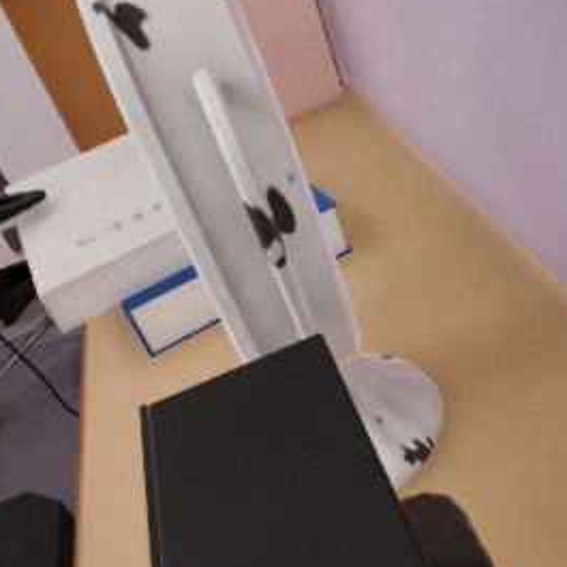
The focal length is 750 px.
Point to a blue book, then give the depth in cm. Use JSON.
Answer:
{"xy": [172, 302], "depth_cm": 51.6}

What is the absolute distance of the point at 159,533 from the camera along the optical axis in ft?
0.448

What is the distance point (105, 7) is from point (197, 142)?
4.6 centimetres

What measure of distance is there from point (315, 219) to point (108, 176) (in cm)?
41.1

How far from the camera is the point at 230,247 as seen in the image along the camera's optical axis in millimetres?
251

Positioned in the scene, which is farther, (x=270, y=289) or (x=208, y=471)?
(x=270, y=289)

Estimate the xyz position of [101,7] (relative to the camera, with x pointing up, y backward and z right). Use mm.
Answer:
(80, -229, -52)

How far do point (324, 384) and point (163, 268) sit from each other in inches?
14.82

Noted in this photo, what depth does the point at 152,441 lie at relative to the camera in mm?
158

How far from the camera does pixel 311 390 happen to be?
0.153m

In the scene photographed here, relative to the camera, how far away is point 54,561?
1.206 metres

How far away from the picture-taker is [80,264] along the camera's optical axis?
512mm

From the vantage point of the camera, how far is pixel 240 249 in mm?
252

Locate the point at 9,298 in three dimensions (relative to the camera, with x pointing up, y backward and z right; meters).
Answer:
(-0.011, -0.604, -0.203)

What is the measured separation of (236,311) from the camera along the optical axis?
0.260 m

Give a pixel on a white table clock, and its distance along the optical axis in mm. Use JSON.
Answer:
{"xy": [234, 191], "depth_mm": 242}

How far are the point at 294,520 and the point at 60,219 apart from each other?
496mm

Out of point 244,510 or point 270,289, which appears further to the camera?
point 270,289
